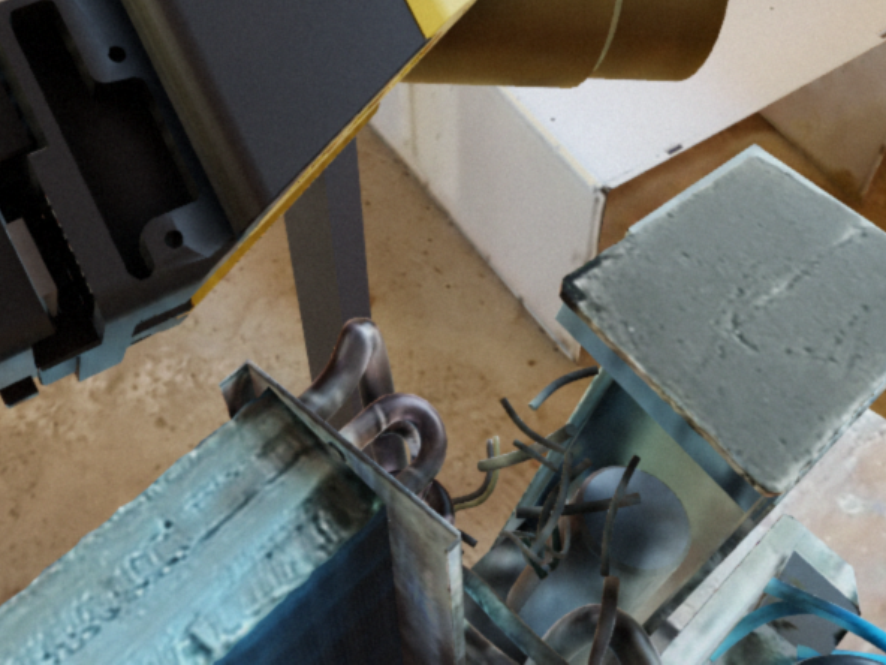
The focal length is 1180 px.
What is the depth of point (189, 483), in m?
0.315
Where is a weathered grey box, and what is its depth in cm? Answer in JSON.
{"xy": [675, 450], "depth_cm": 46.5}
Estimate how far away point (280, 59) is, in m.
0.153
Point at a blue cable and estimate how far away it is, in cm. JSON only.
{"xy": [883, 641], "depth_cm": 36.9}
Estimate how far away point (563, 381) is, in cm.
39.2
